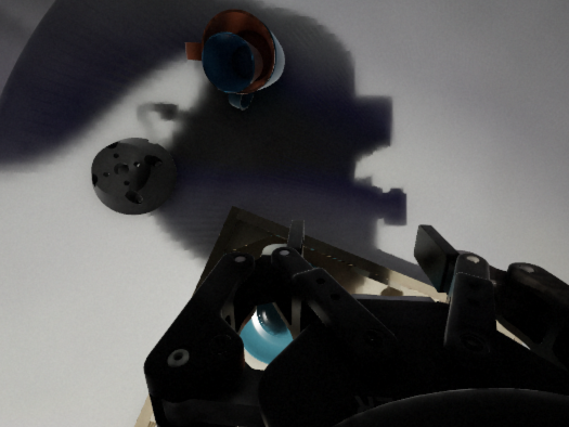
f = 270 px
From the lens, the blue cup seen at column 236, row 64 is about 10.1 inches away.
Judging by eye, the point at column 78, row 337 is 10.2 inches from the camera.
The point at column 219, row 98 sits 11.2 inches from the camera.
Subtracting the depth of the point at column 223, row 73 from that of the point at column 300, row 72 gives 2.0 inches.
The image puts the point at column 110, row 236 at a depth of 10.5 inches.
Along the camera's viewing axis, the point at column 360, row 221 is 11.1 inches out.
Seen from the camera, the point at column 458, row 173 lies at a depth of 11.5 inches.
